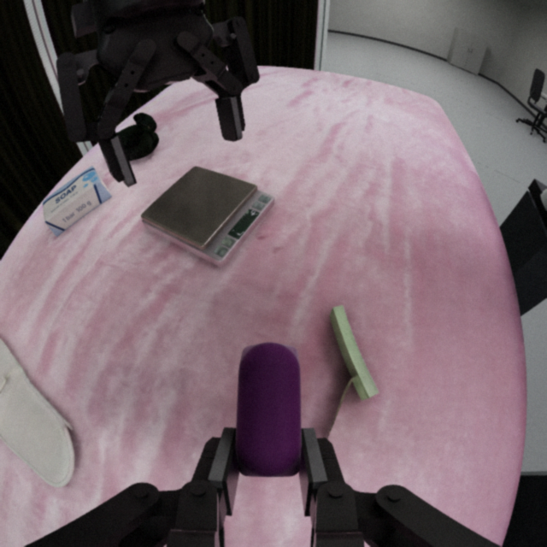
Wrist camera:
**Let me check the distance from the green strip at 355,381 to the purple block at 280,373. (in centimetres) Just the number.**
11.7

**How far away from the viewer does the green strip at 355,381 sit in centimetres? Just the number.**
18.7

**Which one is more distant from the lens: the purple block at 280,373 or the kitchen scale at 193,203?**
kitchen scale

